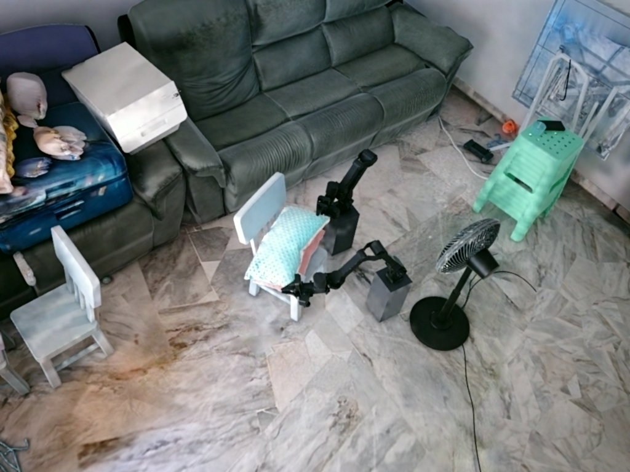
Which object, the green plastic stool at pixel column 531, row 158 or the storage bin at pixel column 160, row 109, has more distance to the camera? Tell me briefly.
the green plastic stool
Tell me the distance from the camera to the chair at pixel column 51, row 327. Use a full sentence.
The camera is 2.59 metres from the chair at pixel column 51, row 327.
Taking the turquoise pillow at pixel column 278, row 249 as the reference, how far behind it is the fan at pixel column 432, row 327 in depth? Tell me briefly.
Around 0.40 metres deeper.
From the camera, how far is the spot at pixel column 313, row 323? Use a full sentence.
The camera is 3.06 metres from the spot at pixel column 313, row 323.
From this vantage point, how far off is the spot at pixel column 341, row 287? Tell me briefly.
Close to 3.22 metres.
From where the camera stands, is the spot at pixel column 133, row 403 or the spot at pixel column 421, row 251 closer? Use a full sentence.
The nearer one is the spot at pixel column 133, row 403.
